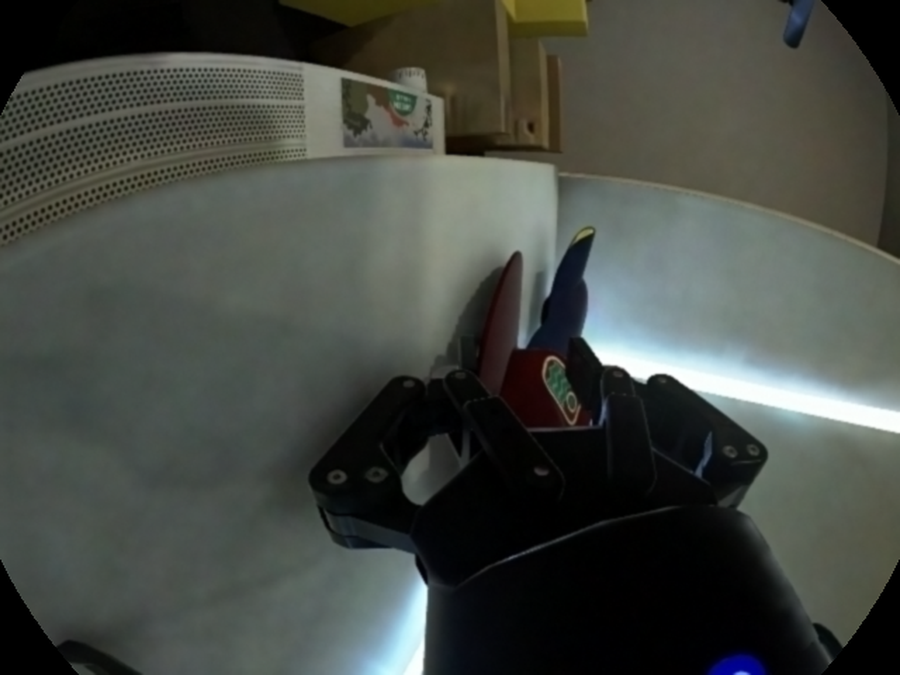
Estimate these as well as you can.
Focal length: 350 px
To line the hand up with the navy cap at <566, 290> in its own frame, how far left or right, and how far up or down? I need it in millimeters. Right by 97 millimeters, down by 32 millimeters.
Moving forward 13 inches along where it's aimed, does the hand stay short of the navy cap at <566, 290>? No.
